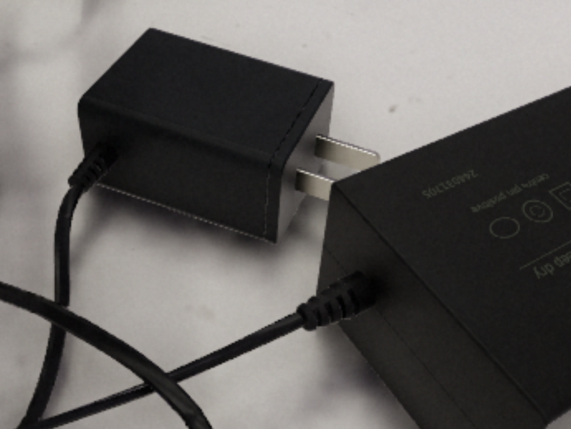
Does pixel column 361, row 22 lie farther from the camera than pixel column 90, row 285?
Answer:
yes
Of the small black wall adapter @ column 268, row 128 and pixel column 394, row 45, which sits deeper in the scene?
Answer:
pixel column 394, row 45
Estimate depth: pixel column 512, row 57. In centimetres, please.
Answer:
24.3cm
